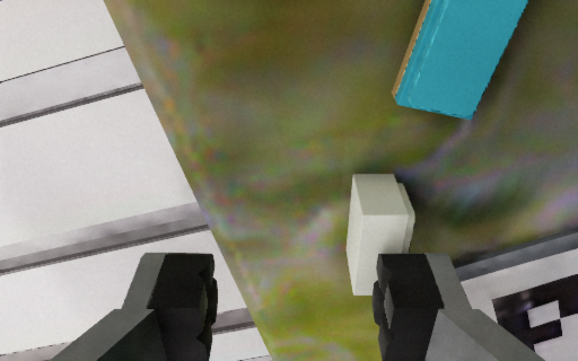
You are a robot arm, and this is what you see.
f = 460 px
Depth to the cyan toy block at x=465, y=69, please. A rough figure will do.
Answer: 3 in
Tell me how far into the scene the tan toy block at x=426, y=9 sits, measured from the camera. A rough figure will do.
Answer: 3 in
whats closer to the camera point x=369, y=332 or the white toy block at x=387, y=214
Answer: the white toy block at x=387, y=214
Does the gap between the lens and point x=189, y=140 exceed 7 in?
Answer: no
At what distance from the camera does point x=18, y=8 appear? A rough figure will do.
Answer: 3 in
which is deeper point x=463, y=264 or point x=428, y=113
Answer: point x=463, y=264
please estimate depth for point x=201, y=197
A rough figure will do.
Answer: 4 in
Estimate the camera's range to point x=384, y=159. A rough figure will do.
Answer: 4 in
